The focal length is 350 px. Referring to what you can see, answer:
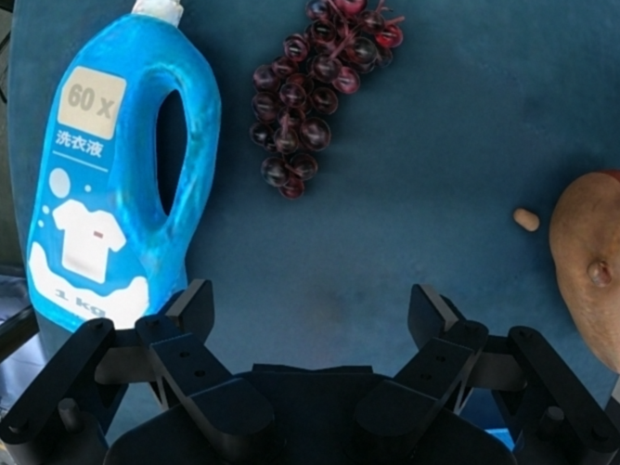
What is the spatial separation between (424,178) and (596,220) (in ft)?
0.446

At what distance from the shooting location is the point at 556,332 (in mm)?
296

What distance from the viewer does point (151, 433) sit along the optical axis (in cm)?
5.7

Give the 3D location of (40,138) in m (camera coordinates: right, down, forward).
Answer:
(-0.239, -0.084, 0.241)

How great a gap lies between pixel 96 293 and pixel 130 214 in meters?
0.057

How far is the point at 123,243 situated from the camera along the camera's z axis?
193mm

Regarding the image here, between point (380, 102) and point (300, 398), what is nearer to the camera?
point (300, 398)

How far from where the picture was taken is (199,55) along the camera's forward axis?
0.193m

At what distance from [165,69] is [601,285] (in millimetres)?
320

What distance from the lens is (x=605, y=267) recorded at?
0.595 feet

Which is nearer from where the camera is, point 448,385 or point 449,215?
point 448,385

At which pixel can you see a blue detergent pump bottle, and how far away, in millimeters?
(90,191), 181 millimeters

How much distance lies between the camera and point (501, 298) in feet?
0.930

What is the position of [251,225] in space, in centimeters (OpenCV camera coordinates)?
(-4.4, -0.6, 26.4)

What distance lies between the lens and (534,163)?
255 mm

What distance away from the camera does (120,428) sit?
0.314 meters

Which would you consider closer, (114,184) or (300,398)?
(300,398)

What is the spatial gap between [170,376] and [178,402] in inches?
0.80
